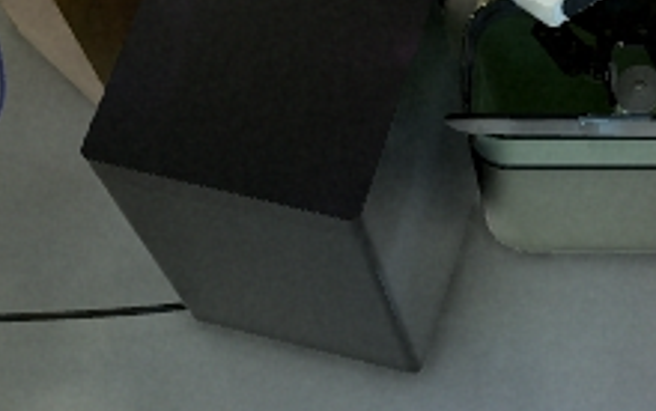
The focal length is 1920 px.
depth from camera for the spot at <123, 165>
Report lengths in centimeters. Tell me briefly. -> It's roughly 129cm from the lens.
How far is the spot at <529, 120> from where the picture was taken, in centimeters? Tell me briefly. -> Roughly 126cm.
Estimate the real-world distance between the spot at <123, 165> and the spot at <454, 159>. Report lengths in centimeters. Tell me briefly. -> roughly 30cm
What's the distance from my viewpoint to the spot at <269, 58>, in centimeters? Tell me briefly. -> Maybe 131cm.
